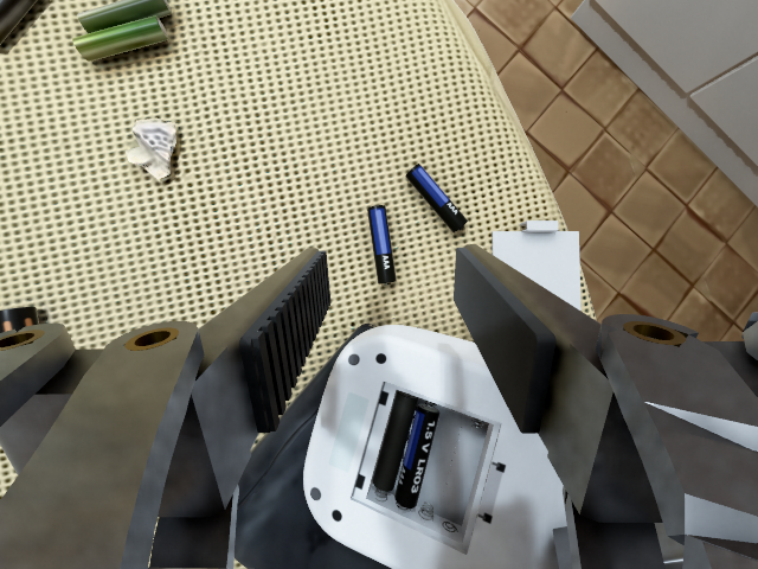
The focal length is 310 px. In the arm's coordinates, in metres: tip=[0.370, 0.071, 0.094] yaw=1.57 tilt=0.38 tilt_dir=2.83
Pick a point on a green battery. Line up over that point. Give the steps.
Green battery: pixel (100, 49)
Where the gripper would land: (378, 279)
Error right in the image ≈ -0.142 m
Error up in the image ≈ 0.122 m
Image right, in the arm's axes = (cos(yaw), sin(yaw)) = (cos(1.57), sin(1.57)) = (0.001, 1.000)
Image up, in the arm's axes = (-sin(yaw), cos(yaw)) = (-1.000, 0.001)
Move = error right × image right + error up × image up = -0.142 × (0.001, 1.000) + 0.122 × (-1.000, 0.001) = (-0.122, -0.142) m
Target = tip + move = (0.370, 0.071) + (-0.122, -0.142) = (0.248, -0.071) m
Length of the move = √((-0.122)² + (-0.142)²) = 0.187 m
Lined up already (within 0.02 m)? 0.187 ≥ 0.02, so no
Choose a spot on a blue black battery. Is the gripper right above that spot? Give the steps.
Blue black battery: pixel (376, 213)
Where the gripper would land: (378, 279)
Error right in the image ≈ -0.001 m
Error up in the image ≈ 0.035 m
Image right, in the arm's axes = (cos(yaw), sin(yaw)) = (cos(1.57), sin(1.57)) = (0.001, 1.000)
Image up, in the arm's axes = (-sin(yaw), cos(yaw)) = (-1.000, 0.001)
Move = error right × image right + error up × image up = -0.001 × (0.001, 1.000) + 0.035 × (-1.000, 0.001) = (-0.035, -0.001) m
Target = tip + move = (0.370, 0.071) + (-0.035, -0.001) = (0.335, 0.070) m
Length of the move = √((-0.035)² + (-0.001)²) = 0.035 m
Lined up (within 0.02 m)? 0.035 ≥ 0.02, so no
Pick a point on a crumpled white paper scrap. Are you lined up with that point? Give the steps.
Crumpled white paper scrap: pixel (160, 139)
Where the gripper would land: (378, 279)
Error right in the image ≈ -0.113 m
Error up in the image ≈ 0.076 m
Image right, in the arm's axes = (cos(yaw), sin(yaw)) = (cos(1.57), sin(1.57)) = (0.001, 1.000)
Image up, in the arm's axes = (-sin(yaw), cos(yaw)) = (-1.000, 0.001)
Move = error right × image right + error up × image up = -0.113 × (0.001, 1.000) + 0.076 × (-1.000, 0.001) = (-0.076, -0.113) m
Target = tip + move = (0.370, 0.071) + (-0.076, -0.113) = (0.294, -0.042) m
Length of the move = √((-0.076)² + (-0.113)²) = 0.136 m
Lined up (within 0.02 m)? 0.136 ≥ 0.02, so no
